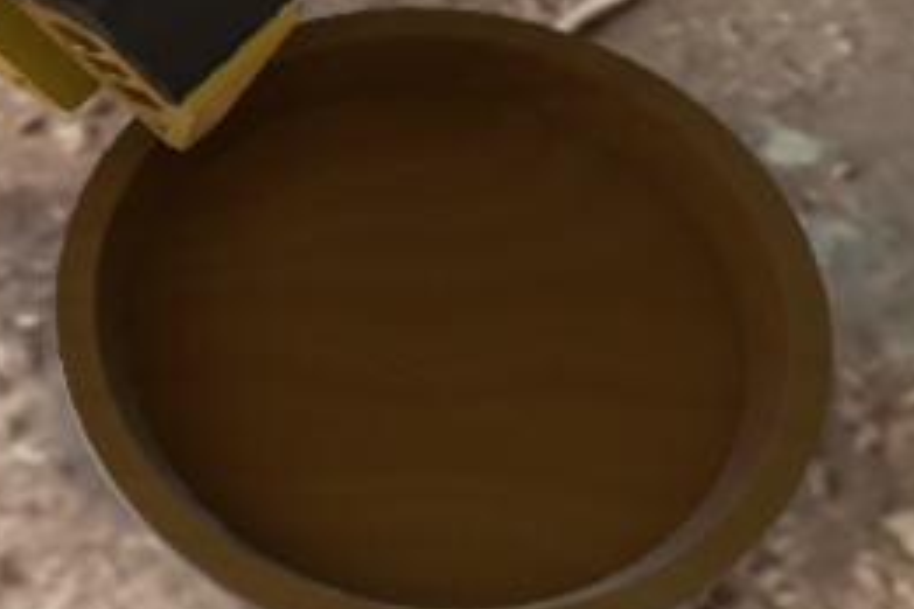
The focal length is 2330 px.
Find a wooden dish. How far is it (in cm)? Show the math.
Location: (516, 456)
Opposite edges: (56, 336), (833, 336)
Size in pixels = 833 - 56 = 777 px
Real size ≈ 16.1 cm
Distance = focal length * real size / size in pixels = 2330 * 16.1 / 777 = 48.3 cm
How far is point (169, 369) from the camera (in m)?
0.488
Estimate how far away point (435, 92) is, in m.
0.533
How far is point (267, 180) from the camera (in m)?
0.518
